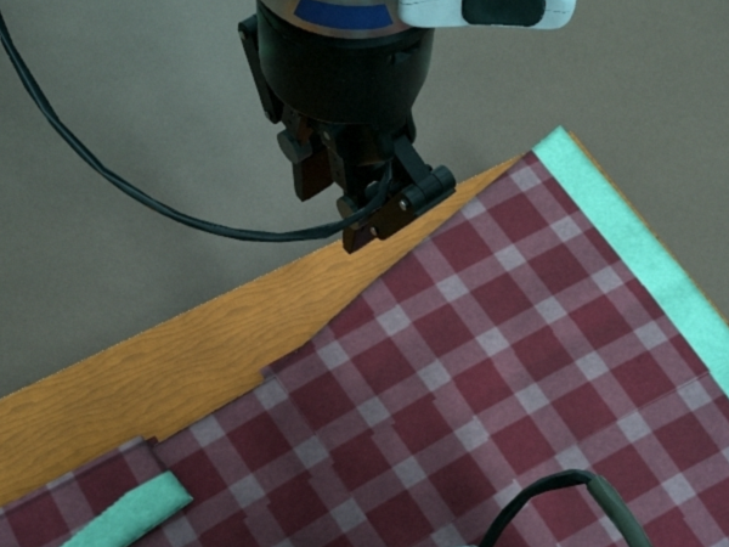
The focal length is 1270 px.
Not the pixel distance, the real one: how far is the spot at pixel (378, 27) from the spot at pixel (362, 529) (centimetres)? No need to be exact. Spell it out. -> twenty-eight centimetres
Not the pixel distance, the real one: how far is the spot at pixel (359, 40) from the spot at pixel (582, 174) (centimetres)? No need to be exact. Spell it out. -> thirty-one centimetres
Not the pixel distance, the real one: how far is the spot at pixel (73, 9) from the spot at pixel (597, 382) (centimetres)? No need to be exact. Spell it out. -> fifty centimetres
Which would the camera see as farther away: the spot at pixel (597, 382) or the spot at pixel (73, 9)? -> the spot at pixel (73, 9)
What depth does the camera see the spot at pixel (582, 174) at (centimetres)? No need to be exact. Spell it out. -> seventy-seven centimetres
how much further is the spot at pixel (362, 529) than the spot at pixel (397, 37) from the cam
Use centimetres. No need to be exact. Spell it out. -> sixteen centimetres
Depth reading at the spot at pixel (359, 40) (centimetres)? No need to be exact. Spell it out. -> forty-nine centimetres
